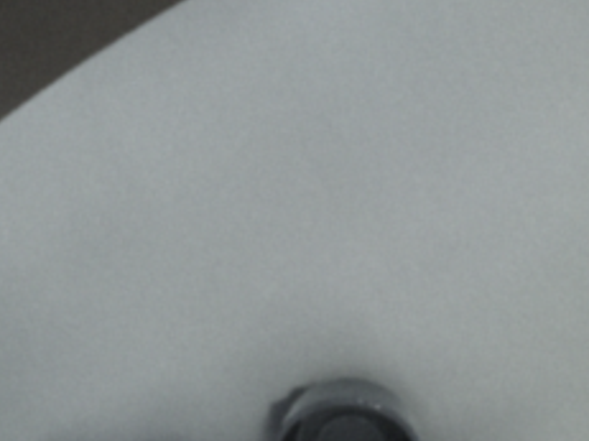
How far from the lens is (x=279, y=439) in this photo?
174 millimetres

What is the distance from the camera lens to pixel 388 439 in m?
0.20

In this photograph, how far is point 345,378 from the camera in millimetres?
198

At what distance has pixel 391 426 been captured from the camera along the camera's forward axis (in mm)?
194

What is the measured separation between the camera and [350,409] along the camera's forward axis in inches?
7.75
